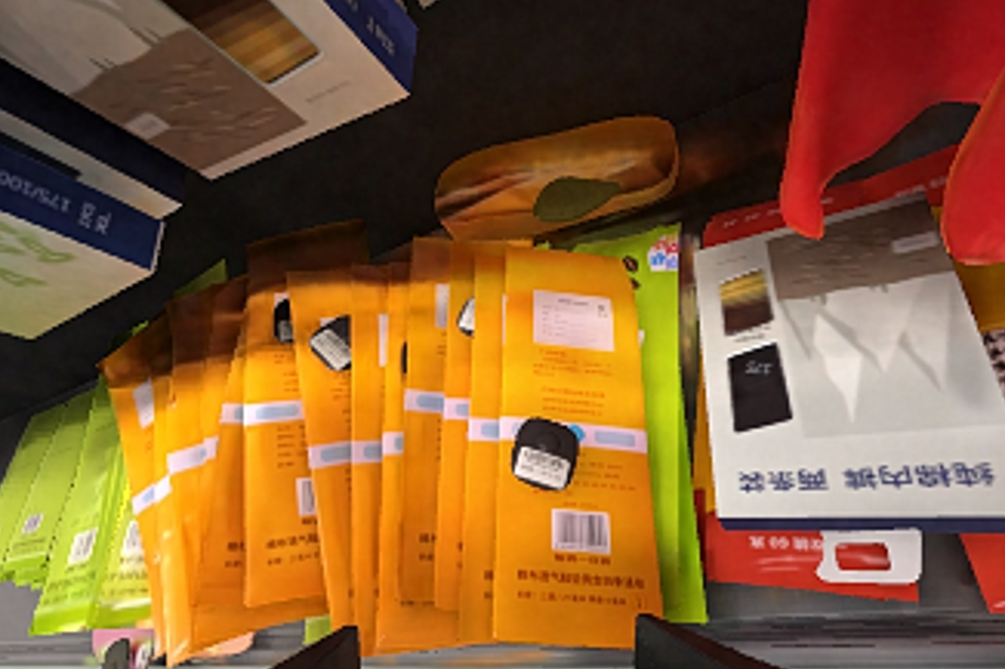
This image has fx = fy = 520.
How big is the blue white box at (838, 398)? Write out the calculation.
True size ≈ 22.5 cm
Edge pixels: (773, 231), (910, 582)
Size in the image = √((910 − 773)² + (582 − 231)²) = 377 px
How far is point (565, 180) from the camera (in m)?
0.419
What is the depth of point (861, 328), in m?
0.298
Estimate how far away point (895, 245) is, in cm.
30.8
